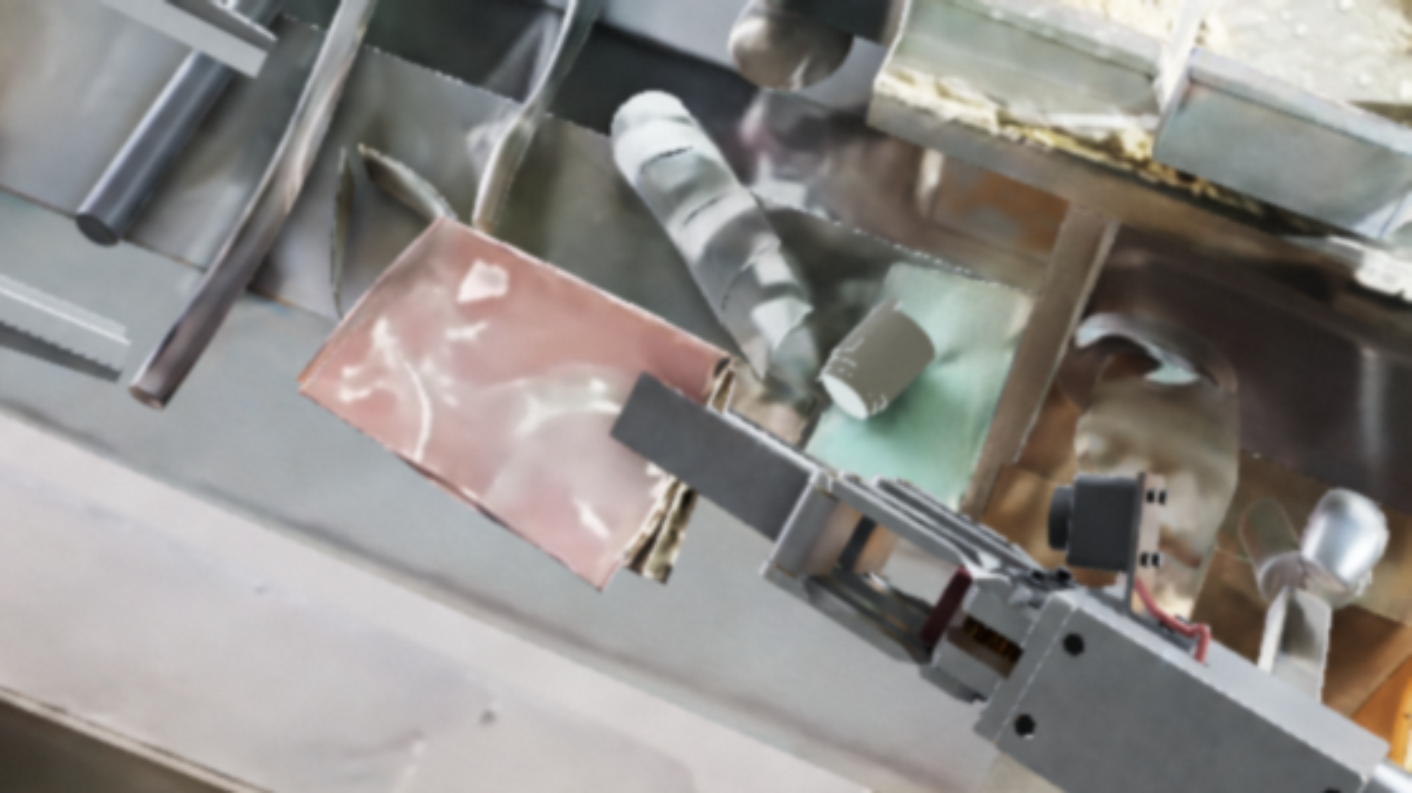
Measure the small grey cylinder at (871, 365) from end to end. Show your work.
Real size ≈ 5.0 cm
Edges: (833, 401), (916, 323)
Size in the image = √((916 − 833)² + (401 − 323)²) = 114 px
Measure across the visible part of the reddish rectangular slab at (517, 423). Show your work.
Real size ≈ 7.6 cm
Edges: (466, 504), (603, 291)
Size in the image = √((603 − 466)² + (504 − 291)²) = 253 px
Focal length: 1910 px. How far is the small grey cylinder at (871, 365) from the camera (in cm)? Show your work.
Distance = focal length × real size ÷ size in the image = 1910 × 5.0 ÷ 114 = 83.8 cm
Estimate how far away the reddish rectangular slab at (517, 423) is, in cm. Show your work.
Distance = focal length × real size ÷ size in the image = 1910 × 7.6 ÷ 253 = 57.4 cm
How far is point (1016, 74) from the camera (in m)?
0.604
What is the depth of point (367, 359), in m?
0.581
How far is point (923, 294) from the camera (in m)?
0.865
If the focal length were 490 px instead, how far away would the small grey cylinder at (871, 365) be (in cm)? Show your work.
Distance = focal length × real size ÷ size in the image = 490 × 5.0 ÷ 114 = 21.5 cm
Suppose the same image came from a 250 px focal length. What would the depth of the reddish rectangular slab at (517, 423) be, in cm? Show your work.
Distance = focal length × real size ÷ size in the image = 250 × 7.6 ÷ 253 = 7.5 cm
